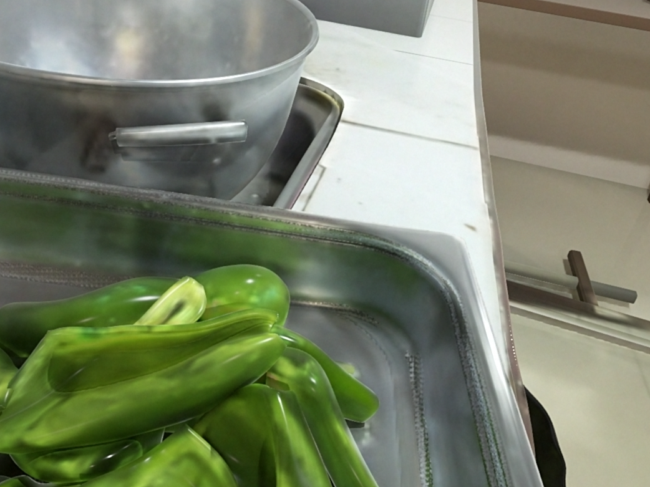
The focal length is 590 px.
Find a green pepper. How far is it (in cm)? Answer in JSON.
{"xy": [98, 372], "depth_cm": 25.5}
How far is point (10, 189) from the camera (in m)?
0.326
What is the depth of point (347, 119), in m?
0.634
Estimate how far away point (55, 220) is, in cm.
33.2
